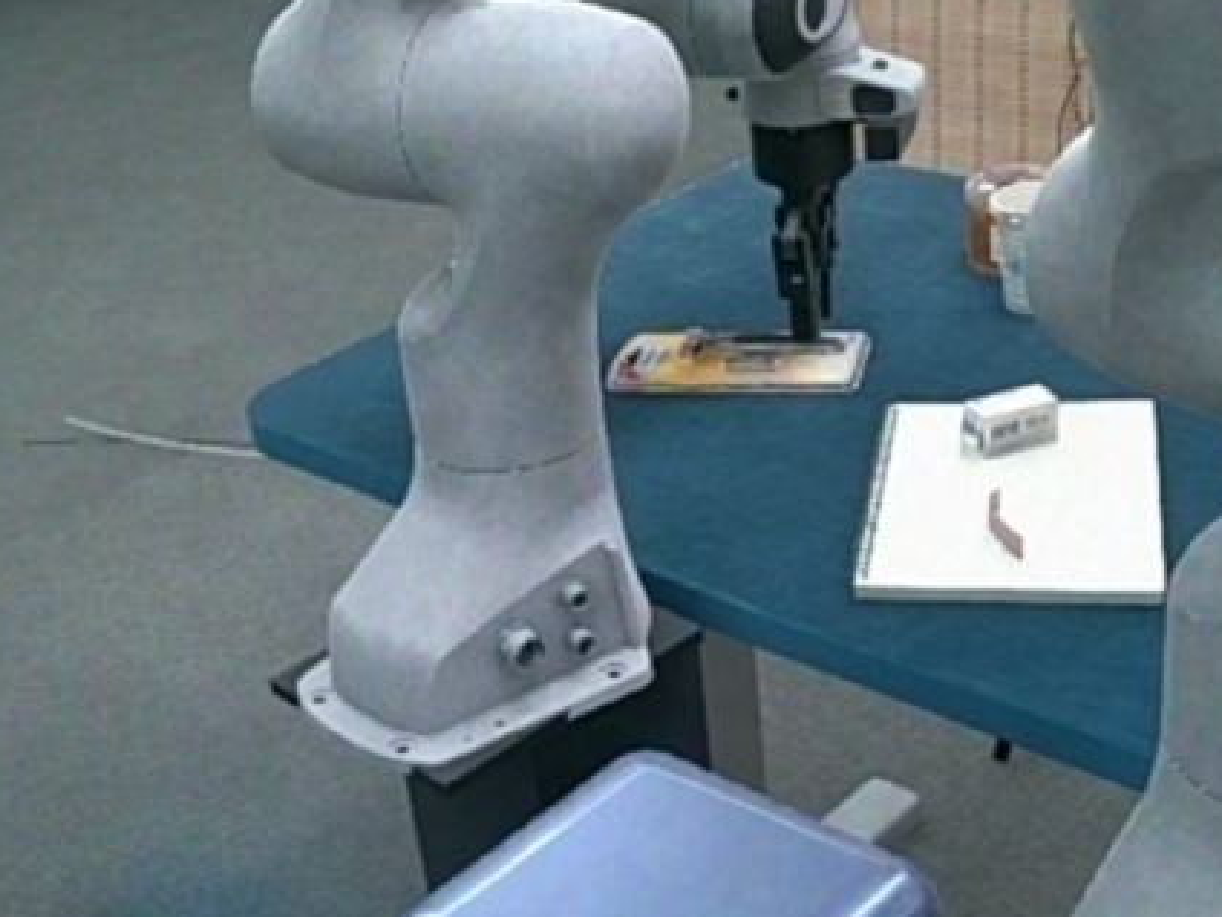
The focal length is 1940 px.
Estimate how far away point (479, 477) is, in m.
1.08
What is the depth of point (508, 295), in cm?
101.8
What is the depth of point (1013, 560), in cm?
118.7
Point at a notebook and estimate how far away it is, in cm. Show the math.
Location: (1079, 526)
Edge pixels: (865, 501), (1158, 501)
Size in pixels = 1158 − 865 = 293 px
Physical size ≈ 18.5 cm
Depth = focal length × physical size / size in pixels = 1940 × 18.5 / 293 = 122.5 cm
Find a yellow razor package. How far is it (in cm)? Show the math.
Location: (701, 356)
Edge pixels: (617, 358), (864, 363)
Size in pixels = √((864 − 617)² + (363 − 358)²) = 247 px
Physical size ≈ 19.5 cm
Depth = focal length × physical size / size in pixels = 1940 × 19.5 / 247 = 153.2 cm
